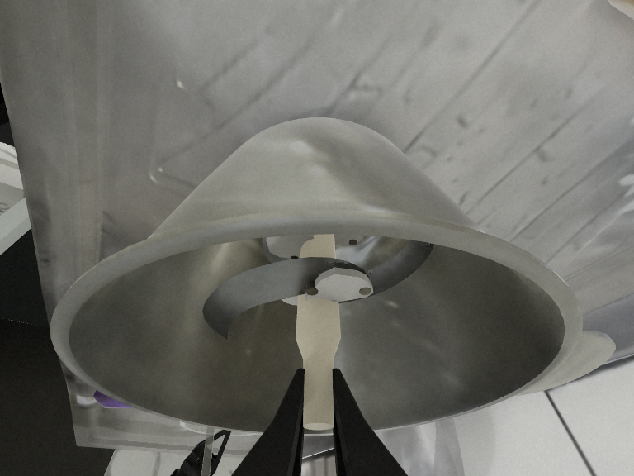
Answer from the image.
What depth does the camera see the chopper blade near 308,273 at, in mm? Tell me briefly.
From where the picture was taken, the chopper blade near 308,273 is about 128mm away.
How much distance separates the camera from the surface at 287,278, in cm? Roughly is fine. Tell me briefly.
The camera is separated from the surface at 287,278 by 13cm.
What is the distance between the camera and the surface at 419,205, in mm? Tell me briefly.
The estimated depth of the surface at 419,205 from the camera is 73mm.
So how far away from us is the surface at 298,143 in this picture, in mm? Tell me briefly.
From where the picture was taken, the surface at 298,143 is about 105mm away.
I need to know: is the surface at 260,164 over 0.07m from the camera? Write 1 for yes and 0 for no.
1
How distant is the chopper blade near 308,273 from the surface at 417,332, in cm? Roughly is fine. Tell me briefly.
Measured point to point, the surface at 417,332 and the chopper blade near 308,273 are 10cm apart.
